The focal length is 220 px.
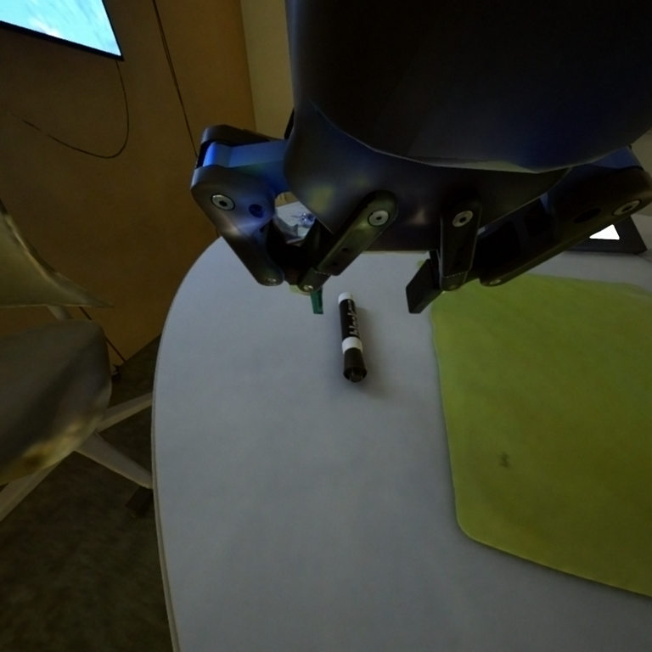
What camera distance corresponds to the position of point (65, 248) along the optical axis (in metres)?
0.811

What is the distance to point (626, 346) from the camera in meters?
0.228

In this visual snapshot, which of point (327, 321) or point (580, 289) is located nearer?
point (327, 321)

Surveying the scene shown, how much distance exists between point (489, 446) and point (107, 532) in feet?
3.311

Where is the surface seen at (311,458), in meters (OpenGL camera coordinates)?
(-0.009, -0.085, -0.143)

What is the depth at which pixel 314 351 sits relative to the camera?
216 millimetres

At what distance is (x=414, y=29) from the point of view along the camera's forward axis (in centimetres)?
2.5

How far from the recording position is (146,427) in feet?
2.818

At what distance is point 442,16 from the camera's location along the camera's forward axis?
0.078ft

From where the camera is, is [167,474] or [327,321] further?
[327,321]

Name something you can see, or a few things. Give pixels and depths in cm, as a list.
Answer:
- chair [51, 362]: 48.1 cm

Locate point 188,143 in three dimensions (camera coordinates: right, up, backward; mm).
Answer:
(-735, 976, -1194)

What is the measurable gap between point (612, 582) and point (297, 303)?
0.929 ft

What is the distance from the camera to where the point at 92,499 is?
2.252 ft

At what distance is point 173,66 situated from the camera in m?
1.044

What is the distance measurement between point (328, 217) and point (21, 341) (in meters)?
0.872

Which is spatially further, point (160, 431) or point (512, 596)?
point (160, 431)

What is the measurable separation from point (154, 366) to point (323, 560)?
128.6 centimetres
